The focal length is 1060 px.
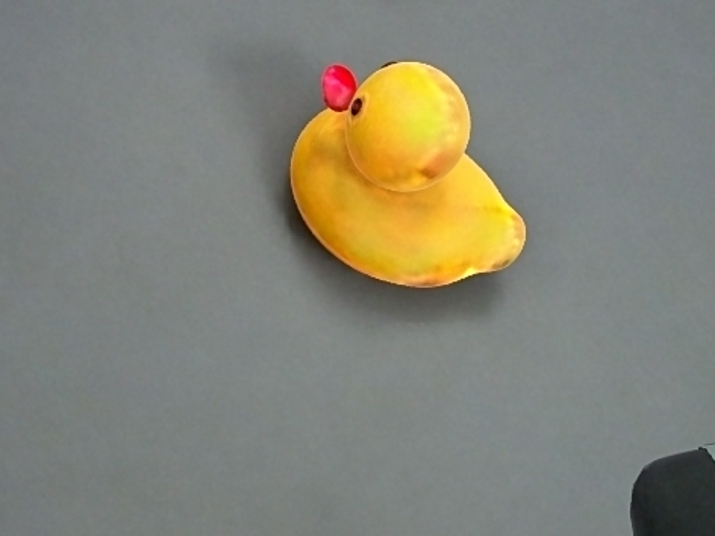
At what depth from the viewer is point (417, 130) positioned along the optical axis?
31.6 cm

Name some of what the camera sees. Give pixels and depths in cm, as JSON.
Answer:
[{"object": "yellow rubber duck", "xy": [409, 209], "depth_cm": 34.8}]

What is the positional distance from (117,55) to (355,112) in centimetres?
9.2

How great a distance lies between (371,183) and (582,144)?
0.126m

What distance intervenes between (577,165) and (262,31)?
0.449 ft

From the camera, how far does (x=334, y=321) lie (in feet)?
1.179

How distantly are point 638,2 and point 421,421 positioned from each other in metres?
0.230

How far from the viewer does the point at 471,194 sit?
36.0 centimetres

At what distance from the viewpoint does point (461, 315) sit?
0.381 metres

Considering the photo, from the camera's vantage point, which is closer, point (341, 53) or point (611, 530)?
point (611, 530)

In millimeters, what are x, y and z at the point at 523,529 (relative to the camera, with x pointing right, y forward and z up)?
(57, 361, -89)

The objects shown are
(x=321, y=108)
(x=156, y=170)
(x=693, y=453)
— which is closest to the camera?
(x=693, y=453)

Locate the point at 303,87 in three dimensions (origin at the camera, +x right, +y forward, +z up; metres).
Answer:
(-0.020, 0.387, 0.066)

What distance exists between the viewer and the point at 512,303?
1.284ft

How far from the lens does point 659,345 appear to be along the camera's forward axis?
0.412 m

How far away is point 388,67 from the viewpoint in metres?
0.329

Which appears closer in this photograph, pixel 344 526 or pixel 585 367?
pixel 344 526

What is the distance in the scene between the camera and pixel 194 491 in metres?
0.320
